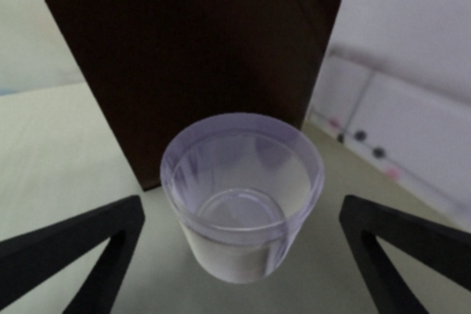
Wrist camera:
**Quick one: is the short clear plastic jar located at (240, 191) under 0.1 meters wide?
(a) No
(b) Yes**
(b) Yes

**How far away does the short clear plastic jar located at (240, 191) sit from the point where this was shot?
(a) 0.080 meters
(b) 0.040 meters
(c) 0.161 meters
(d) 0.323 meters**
(a) 0.080 meters

